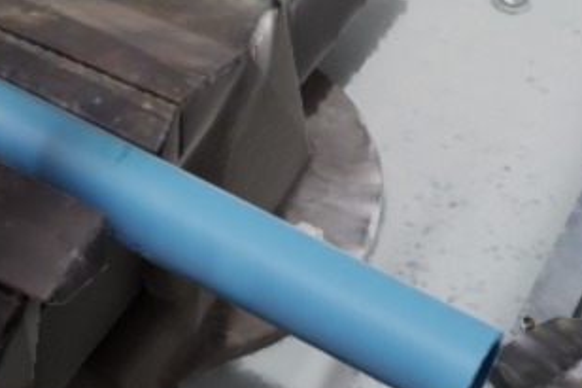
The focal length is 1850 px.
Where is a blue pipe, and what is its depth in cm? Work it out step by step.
Pixel: (346, 318)
Edge pixels: (194, 283), (237, 197)
Span in pixels = sqrt((237 - 194)**2 + (283 - 197)**2) = 96 px
True span ~ 2.1 cm
Distance from the camera = focal length * true span / span in pixels = 1850 * 2.1 / 96 = 40.5 cm
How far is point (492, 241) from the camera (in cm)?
54.0
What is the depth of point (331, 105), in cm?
56.4
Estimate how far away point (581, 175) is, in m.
0.56
